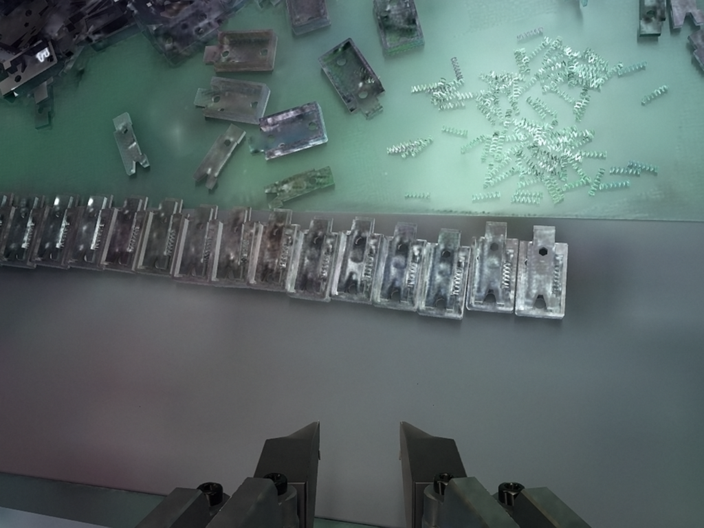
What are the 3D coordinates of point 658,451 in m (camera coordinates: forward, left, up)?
(0.241, -0.114, -0.070)

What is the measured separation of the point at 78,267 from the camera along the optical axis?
311 mm

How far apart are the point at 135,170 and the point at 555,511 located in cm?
26.8

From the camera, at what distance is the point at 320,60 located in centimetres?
30.6

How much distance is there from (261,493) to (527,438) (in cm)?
16.1

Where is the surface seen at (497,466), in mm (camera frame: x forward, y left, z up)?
(252, -57, -79)

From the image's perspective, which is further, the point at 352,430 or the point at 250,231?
the point at 250,231

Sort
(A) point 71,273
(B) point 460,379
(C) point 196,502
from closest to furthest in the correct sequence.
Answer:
1. (C) point 196,502
2. (B) point 460,379
3. (A) point 71,273

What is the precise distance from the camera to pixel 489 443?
0.26 metres

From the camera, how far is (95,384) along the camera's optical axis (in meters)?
0.30

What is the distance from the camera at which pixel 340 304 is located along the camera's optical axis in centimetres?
28.1

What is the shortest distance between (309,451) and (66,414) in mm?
188

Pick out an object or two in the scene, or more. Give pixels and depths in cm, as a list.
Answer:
- notched bar (216, 158): 30.9 cm
- translucent housing (346, 78): 30.6 cm
- finished housing (320, 256): 28.1 cm

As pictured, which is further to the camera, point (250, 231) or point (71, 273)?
point (71, 273)

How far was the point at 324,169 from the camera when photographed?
0.29 meters

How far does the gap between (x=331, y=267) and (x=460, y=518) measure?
169 mm

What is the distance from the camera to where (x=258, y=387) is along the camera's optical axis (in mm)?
282

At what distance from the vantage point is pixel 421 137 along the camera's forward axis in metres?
0.29
